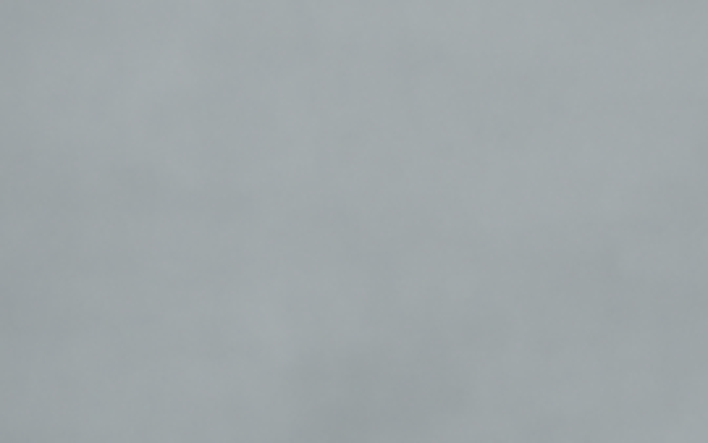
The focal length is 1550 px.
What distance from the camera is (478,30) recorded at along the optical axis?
0.095 meters

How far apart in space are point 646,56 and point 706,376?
2.0 cm

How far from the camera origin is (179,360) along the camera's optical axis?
3.74 inches

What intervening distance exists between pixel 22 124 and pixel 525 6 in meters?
0.031

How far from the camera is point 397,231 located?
0.095 metres

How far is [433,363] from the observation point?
0.313 feet

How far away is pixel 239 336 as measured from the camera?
9.5cm

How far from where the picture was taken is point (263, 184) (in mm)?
95

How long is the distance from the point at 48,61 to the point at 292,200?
0.056 ft

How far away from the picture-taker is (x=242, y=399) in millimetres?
95

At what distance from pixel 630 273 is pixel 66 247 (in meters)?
0.034

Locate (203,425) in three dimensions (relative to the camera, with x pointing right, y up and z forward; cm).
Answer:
(-0.9, -1.3, 9.5)

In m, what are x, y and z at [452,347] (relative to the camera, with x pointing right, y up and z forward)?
(0.006, -0.008, 0.095)

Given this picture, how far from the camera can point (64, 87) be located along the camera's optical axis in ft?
0.308

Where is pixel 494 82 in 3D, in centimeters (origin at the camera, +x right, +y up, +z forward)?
(0.9, 0.8, 9.5)

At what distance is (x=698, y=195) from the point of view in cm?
9.5

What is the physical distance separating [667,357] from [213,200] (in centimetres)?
2.9
